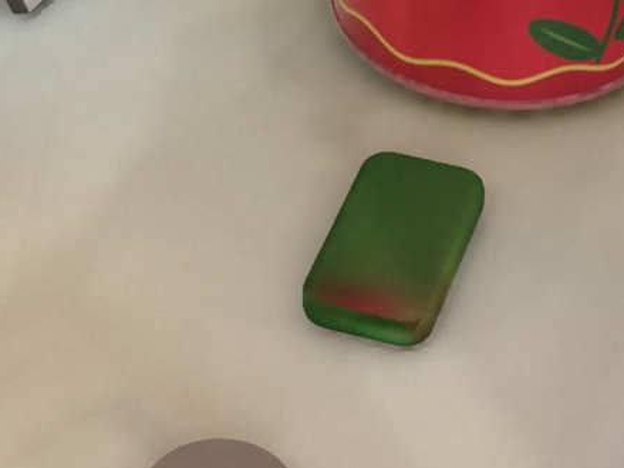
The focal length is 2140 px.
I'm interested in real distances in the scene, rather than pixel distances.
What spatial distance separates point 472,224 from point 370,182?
3.8 cm

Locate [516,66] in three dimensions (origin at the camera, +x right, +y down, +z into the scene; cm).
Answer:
(7.2, -5.9, 75.6)

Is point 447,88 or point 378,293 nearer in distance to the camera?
point 378,293

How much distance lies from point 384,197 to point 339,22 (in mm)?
107

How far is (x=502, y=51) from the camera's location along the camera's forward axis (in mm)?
752

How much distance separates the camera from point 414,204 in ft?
2.35

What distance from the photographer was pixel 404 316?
2.221ft

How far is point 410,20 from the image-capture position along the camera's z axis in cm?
75.8

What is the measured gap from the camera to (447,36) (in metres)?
0.75

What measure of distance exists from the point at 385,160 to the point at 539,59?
0.229 ft

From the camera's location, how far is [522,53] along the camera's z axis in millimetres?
752

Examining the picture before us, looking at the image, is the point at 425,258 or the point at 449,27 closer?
the point at 425,258

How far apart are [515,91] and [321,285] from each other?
12.5 centimetres

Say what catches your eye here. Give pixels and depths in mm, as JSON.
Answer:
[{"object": "green rounded block", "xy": [388, 241], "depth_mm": 701}]

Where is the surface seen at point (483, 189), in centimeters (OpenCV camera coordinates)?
(5.8, -1.5, 72.6)

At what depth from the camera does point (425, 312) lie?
0.68 m

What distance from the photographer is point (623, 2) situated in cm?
75.1

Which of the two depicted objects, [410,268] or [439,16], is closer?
[410,268]
